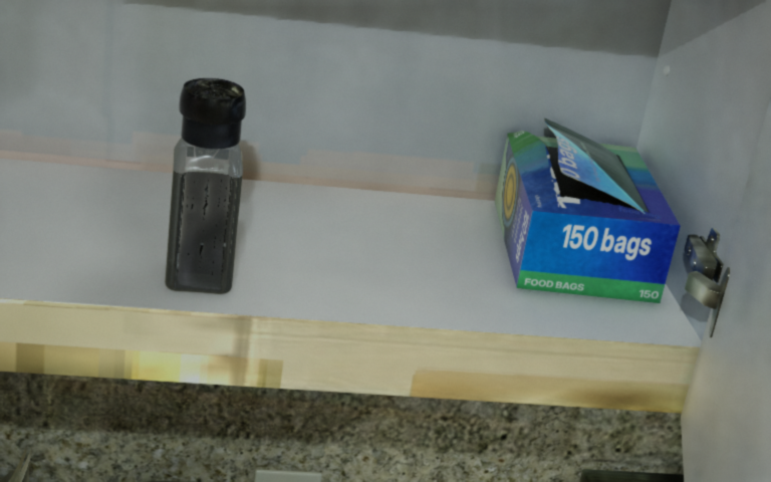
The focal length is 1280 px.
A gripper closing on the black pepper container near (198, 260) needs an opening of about 5.4 cm.
